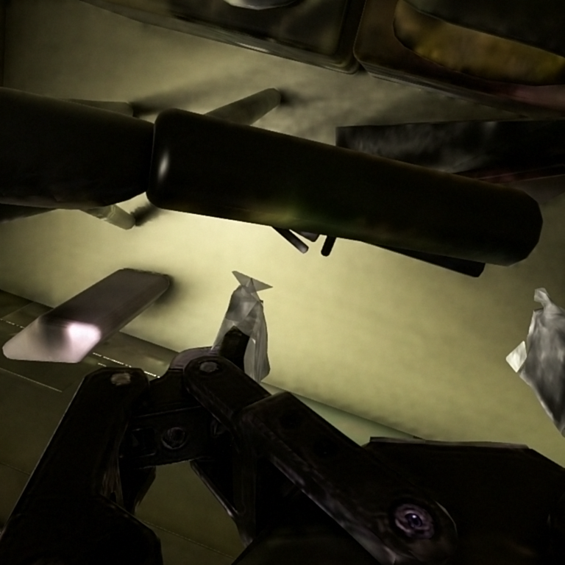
Forward gap along the tool axis between gripper tips and the small grey box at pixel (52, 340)?
5.3 centimeters.

Forward gap along the tool axis between gripper tips and the spot at pixel (37, 309)?
13.8 centimeters.

Forward gap along the tool axis between gripper tips and the spot at pixel (223, 94)?
12.8 centimeters.

Forward gap along the tool axis between gripper tips and the spot at pixel (187, 222)?
12.9 centimeters.

